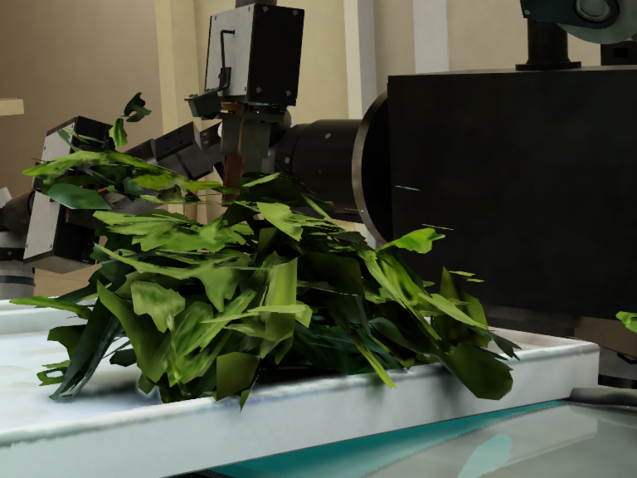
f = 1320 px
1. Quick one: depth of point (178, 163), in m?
around 1.72m
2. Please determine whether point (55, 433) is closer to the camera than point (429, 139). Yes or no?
yes
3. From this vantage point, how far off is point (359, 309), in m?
around 0.83m
